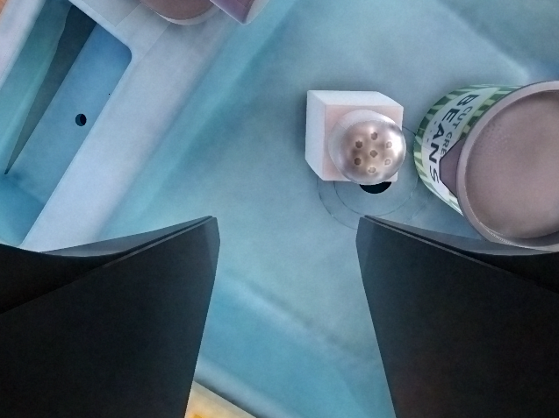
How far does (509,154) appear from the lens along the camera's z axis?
151 millimetres

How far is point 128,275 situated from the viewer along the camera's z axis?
5.6 cm

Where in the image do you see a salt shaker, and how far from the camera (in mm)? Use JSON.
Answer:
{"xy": [346, 145], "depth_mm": 126}

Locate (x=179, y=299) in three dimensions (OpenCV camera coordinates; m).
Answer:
(-0.020, 0.018, 0.082)

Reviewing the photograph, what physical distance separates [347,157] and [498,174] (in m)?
0.07

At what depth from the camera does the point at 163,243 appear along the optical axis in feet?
0.23

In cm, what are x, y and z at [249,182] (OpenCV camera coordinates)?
(-1.5, -1.5, 20.9)

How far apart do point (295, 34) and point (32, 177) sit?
5.62 inches

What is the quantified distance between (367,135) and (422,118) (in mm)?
88

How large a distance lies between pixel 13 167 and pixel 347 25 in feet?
0.56

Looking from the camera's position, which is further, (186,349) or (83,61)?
(83,61)

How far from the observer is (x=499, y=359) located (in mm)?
48

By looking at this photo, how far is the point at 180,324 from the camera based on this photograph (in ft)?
0.28

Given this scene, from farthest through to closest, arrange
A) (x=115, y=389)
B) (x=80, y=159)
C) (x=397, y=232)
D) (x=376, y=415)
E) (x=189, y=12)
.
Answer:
(x=376, y=415) > (x=80, y=159) > (x=189, y=12) > (x=397, y=232) > (x=115, y=389)

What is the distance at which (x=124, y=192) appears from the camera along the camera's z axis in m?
0.16

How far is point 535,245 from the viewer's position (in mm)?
155

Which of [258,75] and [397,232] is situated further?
[258,75]

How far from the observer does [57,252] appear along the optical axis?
55 millimetres
